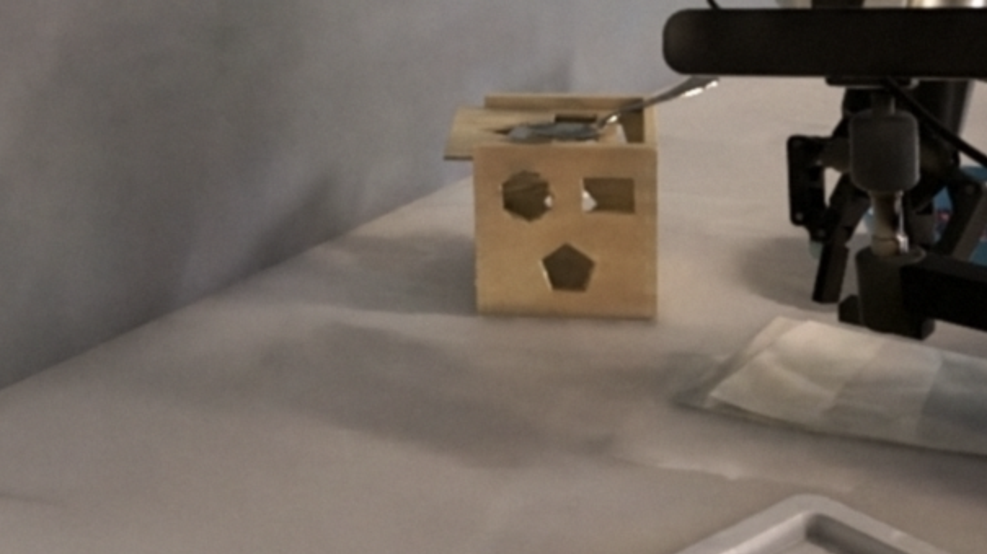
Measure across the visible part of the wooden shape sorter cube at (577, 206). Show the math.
Real size ~ 13.8 cm
Opposite edges: (474, 206), (657, 206)
Size in pixels = 657 - 474 = 183 px
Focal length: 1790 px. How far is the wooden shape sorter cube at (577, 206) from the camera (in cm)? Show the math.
Depth = focal length * real size / size in pixels = 1790 * 13.8 / 183 = 135.0 cm
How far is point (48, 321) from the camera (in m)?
1.351
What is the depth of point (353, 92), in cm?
158.2
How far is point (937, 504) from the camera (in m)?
1.103
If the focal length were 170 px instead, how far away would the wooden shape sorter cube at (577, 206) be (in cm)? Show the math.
Depth = focal length * real size / size in pixels = 170 * 13.8 / 183 = 12.8 cm
